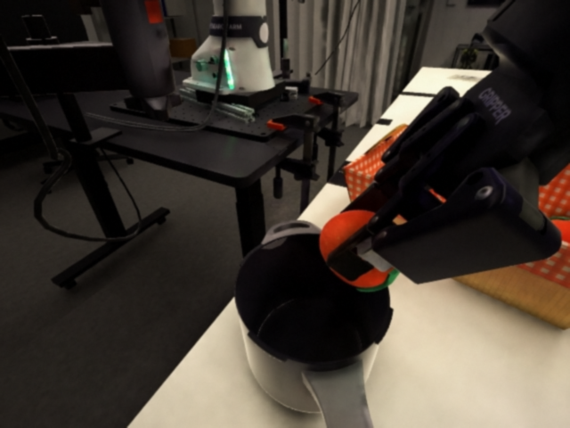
Compute the depth of the spot at pixel (256,20) in camera coordinates.
Options: 384 mm | 155 mm | 606 mm | 244 mm
606 mm
distance camera the spot at pixel (75,394)
Options: 273 mm | 1865 mm | 519 mm | 983 mm
983 mm
The spot at pixel (518,43) — depth?
Options: 218 mm | 101 mm | 472 mm
101 mm
Measure how far the spot at pixel (395,195) and the spot at pixel (518,43) are from each other.
Options: 71 mm | 35 mm | 146 mm
71 mm
How much distance separates the camera from the spot at pixel (458,361)?
Options: 258 mm | 131 mm
258 mm
